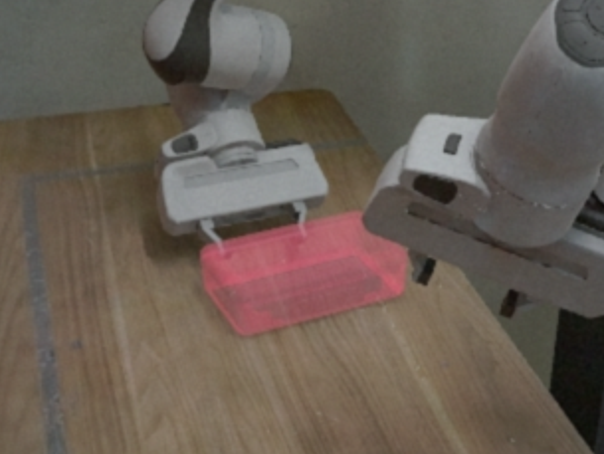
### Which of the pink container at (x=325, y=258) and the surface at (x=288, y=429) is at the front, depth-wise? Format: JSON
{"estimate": "surface at (x=288, y=429)"}

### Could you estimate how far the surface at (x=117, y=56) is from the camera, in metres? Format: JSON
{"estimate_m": 1.68}

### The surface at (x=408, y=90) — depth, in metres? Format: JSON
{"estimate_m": 1.82}

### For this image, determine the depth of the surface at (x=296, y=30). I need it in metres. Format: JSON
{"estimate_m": 1.73}

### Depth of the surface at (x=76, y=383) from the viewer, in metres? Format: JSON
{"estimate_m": 1.08}

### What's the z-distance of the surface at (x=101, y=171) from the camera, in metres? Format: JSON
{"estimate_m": 1.51}

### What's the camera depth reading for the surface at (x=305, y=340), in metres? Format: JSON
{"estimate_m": 1.14}

